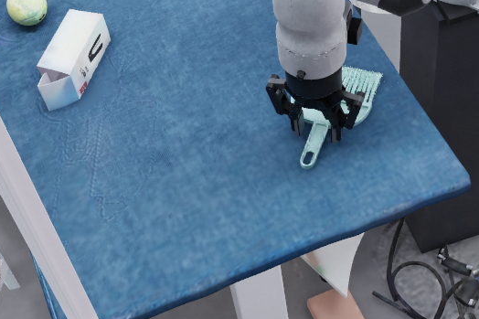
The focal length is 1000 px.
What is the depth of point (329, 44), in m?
1.235
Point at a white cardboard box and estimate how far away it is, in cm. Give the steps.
Pixel: (76, 37)
Edges: (46, 105), (95, 12)
Apparent span = √((95 − 46)² + (105 − 12)²) = 105 px
Physical span ≈ 16.9 cm
Distance = focal length × physical span ÷ apparent span = 1000 × 16.9 ÷ 105 = 161.0 cm
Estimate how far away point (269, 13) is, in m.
1.609
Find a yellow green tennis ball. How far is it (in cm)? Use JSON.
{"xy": [33, 10], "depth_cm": 162.1}
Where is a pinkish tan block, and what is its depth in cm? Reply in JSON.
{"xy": [331, 318], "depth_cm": 203.1}
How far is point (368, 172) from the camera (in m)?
1.401
